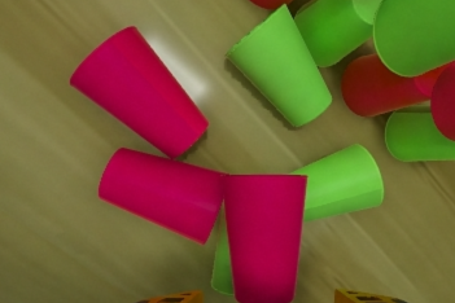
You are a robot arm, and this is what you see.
Say the depth of the green cup at 298,97. Tell me briefly.
Answer: The depth of the green cup at 298,97 is 24 centimeters.
The green cup at 298,97 — how wide is it in reality? Tell me briefly.
Answer: The green cup at 298,97 is roughly 5 centimeters across.
Distance of the pink cup at 259,266 from the lens? Tell me briefly.
Answer: The pink cup at 259,266 sits 18 centimeters from the camera.
